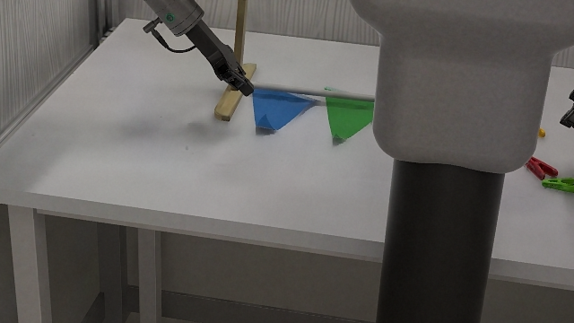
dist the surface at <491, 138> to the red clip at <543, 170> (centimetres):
50
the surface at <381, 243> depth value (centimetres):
139
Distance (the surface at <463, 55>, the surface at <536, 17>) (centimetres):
9
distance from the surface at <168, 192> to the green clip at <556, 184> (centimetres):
56
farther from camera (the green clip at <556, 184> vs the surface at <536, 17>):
green clip at <556, 184>
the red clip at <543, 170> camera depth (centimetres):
158
